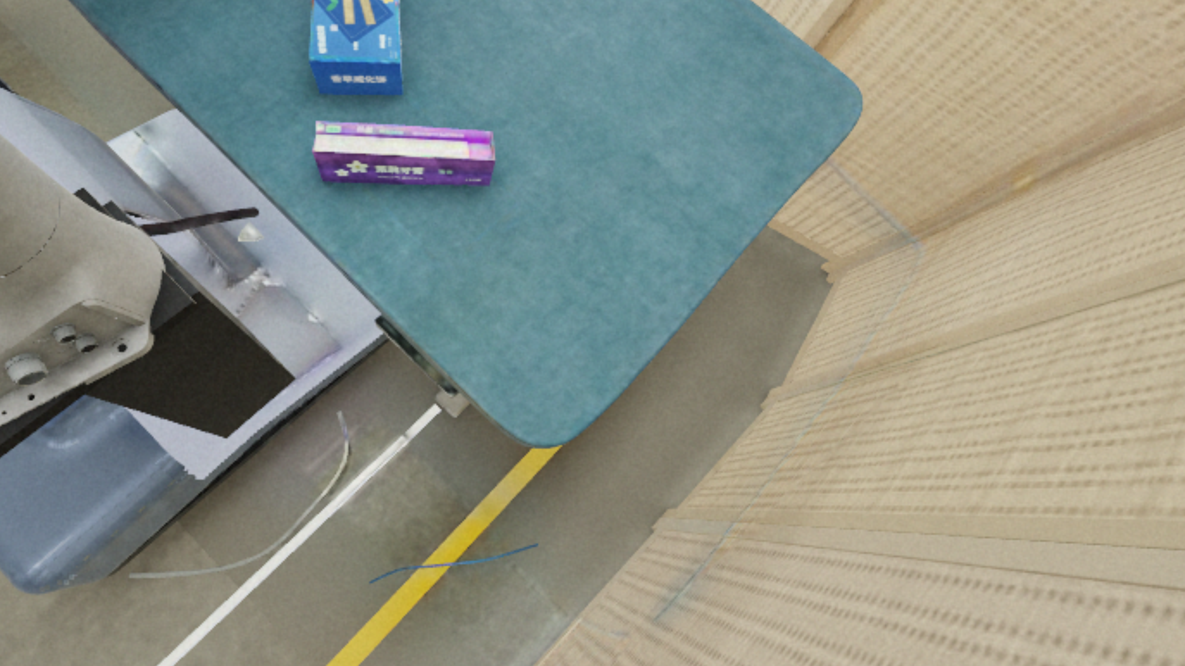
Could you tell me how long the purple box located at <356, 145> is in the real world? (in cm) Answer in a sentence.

At its longest, the purple box located at <356, 145> measures roughly 18.8 centimeters.

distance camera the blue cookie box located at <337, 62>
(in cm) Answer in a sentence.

Seen from the camera, the blue cookie box located at <337, 62> lies at a depth of 62.6 centimeters.

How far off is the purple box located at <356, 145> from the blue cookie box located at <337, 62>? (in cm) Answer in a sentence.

Measured in 3D, the distance from the blue cookie box located at <337, 62> to the purple box located at <356, 145> is 11.2 centimeters.

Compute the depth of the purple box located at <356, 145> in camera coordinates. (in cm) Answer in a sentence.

Measured from the camera, the purple box located at <356, 145> is 59.1 centimeters away.

